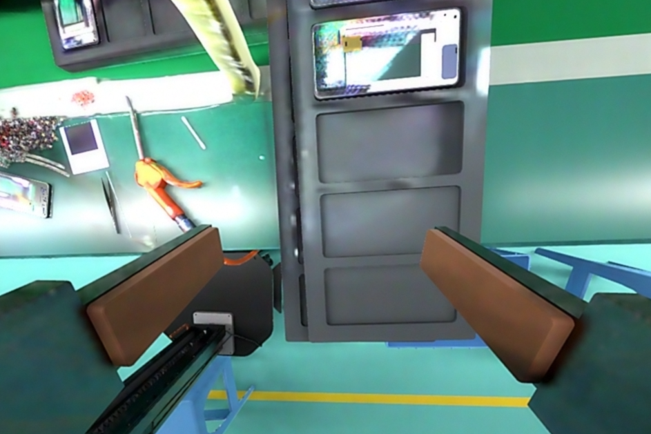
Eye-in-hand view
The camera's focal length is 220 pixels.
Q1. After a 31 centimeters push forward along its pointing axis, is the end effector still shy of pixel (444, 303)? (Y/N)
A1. N

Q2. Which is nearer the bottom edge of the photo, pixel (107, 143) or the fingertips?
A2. the fingertips

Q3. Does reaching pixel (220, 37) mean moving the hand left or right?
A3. left

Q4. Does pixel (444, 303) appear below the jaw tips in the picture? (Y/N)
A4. Y

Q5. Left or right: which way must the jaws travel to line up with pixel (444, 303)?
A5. right

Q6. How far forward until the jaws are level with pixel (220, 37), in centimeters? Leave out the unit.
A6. 31.4

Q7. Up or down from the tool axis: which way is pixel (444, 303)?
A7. down

